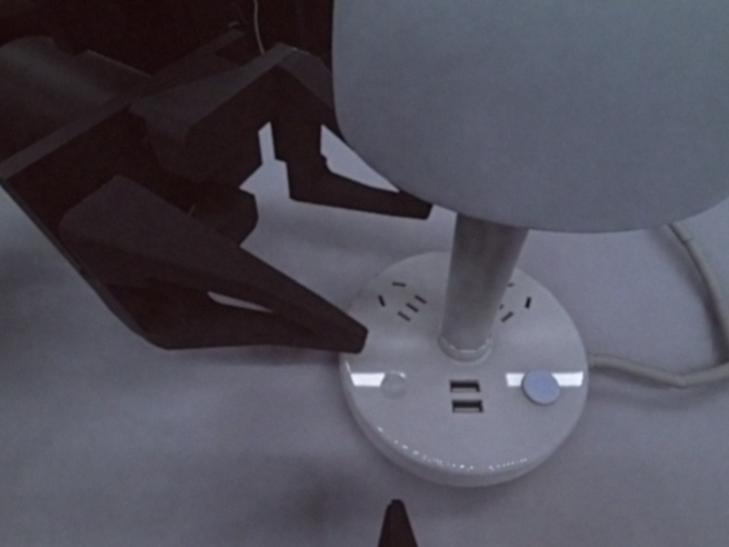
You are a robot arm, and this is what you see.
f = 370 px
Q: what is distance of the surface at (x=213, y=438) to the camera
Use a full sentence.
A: In camera coordinates, the surface at (x=213, y=438) has a depth of 0.18 meters.
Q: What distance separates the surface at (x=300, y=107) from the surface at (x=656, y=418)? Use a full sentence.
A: Taking depth into account, the surface at (x=300, y=107) and the surface at (x=656, y=418) are 0.22 meters apart.
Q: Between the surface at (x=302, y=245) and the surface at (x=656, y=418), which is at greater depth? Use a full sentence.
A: Of the surface at (x=302, y=245) and the surface at (x=656, y=418), the camera is farther from the surface at (x=302, y=245).
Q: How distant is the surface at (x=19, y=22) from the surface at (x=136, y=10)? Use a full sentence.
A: The distance separating the surface at (x=136, y=10) and the surface at (x=19, y=22) is roughly 1.51 meters.
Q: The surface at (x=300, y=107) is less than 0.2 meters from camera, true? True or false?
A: True
